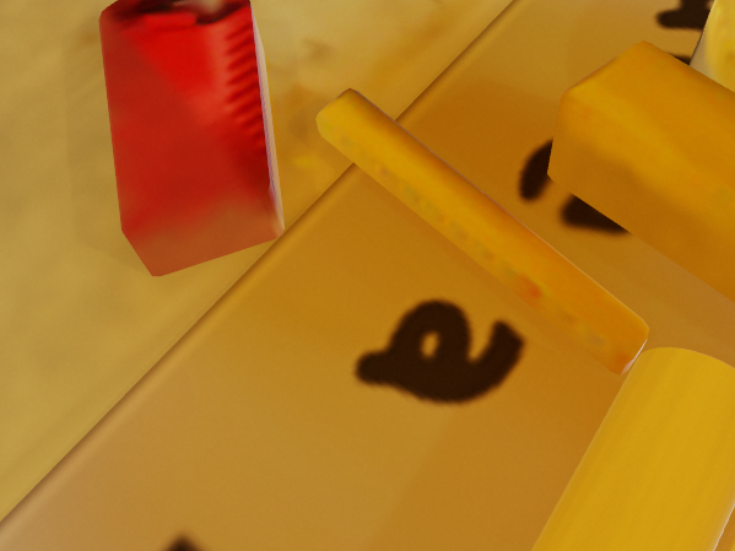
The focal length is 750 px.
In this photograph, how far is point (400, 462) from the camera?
156 mm

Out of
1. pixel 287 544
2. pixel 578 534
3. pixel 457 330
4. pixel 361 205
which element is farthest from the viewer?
pixel 361 205

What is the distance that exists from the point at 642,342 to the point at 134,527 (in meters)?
0.113

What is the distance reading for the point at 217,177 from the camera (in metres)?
0.179

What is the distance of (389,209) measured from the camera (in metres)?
0.190

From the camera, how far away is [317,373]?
169mm

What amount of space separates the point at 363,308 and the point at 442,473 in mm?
43

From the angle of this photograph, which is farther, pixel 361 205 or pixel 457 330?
pixel 361 205

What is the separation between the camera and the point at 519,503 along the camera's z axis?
15.0 centimetres

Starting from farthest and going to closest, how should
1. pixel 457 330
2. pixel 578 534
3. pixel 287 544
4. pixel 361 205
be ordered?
pixel 361 205, pixel 457 330, pixel 287 544, pixel 578 534

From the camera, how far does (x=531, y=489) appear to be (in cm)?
15.1

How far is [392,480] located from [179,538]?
45 mm

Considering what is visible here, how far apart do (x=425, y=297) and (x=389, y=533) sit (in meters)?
0.055

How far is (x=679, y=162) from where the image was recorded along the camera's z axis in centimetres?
15.3

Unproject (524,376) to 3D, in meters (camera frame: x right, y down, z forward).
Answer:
(0.034, 0.022, 0.164)

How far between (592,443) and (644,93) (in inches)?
3.04

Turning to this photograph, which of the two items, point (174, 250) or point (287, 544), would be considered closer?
point (287, 544)

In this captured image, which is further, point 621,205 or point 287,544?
point 621,205

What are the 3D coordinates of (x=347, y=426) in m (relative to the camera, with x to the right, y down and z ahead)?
(-0.004, 0.033, 0.162)

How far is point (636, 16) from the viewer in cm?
21.6

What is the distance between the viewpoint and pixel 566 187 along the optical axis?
18.6 centimetres

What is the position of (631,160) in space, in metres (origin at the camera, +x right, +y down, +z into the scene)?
(0.057, -0.025, 0.162)

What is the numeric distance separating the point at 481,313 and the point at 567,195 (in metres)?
0.040
